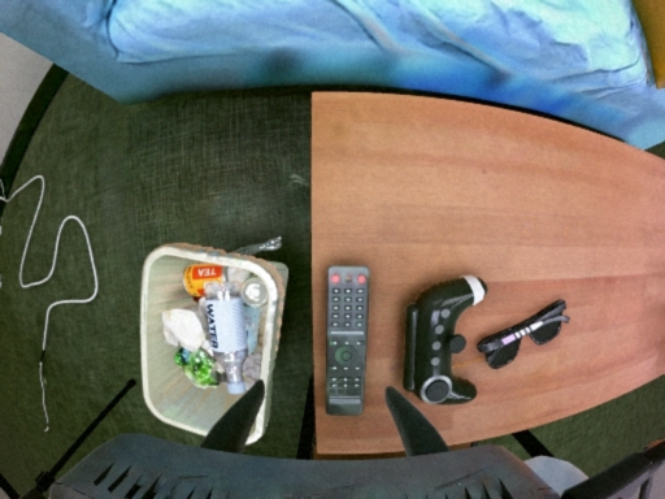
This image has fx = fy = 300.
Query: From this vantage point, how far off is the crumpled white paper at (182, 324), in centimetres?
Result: It's roughly 46.2 cm from the lens.
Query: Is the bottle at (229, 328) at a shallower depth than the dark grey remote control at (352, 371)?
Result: nope
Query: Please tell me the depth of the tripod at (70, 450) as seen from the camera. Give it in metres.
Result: Its depth is about 0.452 m.
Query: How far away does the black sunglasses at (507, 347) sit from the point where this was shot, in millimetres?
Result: Roughly 327 mm.
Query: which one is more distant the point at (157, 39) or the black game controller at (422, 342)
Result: The point at (157, 39).
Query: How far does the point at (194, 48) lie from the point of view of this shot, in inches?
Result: Maybe 18.3 in.
